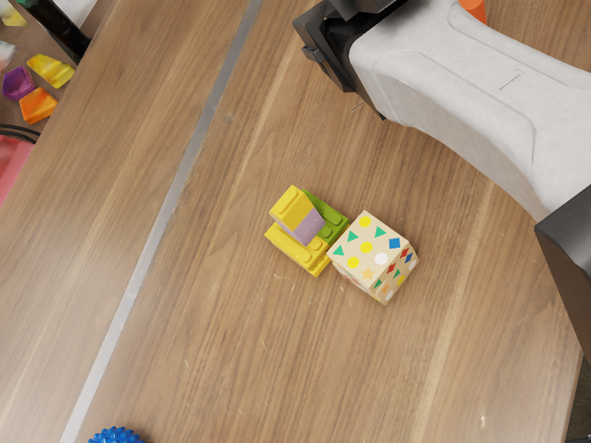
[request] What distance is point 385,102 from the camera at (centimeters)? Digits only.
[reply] 35.8
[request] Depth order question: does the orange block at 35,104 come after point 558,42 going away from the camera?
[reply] yes
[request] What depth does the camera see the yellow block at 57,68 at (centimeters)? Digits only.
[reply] 109.3
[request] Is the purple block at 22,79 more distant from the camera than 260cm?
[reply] no
